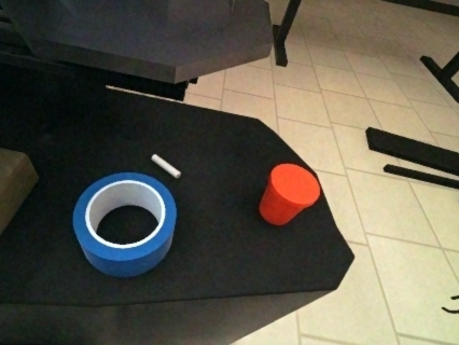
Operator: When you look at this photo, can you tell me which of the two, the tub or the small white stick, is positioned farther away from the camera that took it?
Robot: The farther one is the small white stick.
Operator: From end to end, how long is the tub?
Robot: Looks like 7.8cm.
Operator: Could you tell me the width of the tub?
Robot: Close to 5.3cm.
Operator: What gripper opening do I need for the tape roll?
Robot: Approximately 9.7cm.
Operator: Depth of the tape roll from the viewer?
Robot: 29.0cm, roughly.
